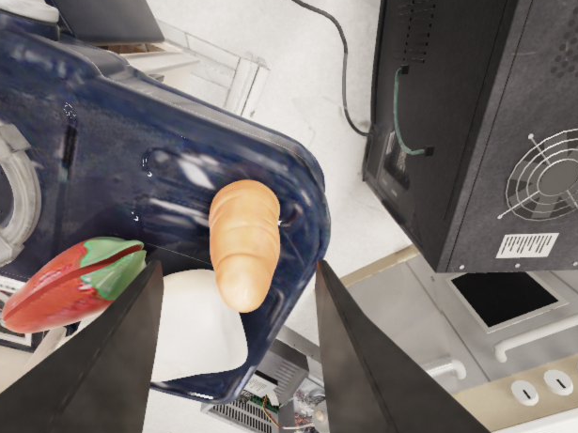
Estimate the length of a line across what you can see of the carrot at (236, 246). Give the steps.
Real span ~ 2.5 cm
Opposite edges: (209, 246), (279, 246)
Span in pixels = 279 - 209 = 70 px
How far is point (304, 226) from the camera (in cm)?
14.4
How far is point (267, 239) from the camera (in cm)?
10.6
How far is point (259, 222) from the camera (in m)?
0.109
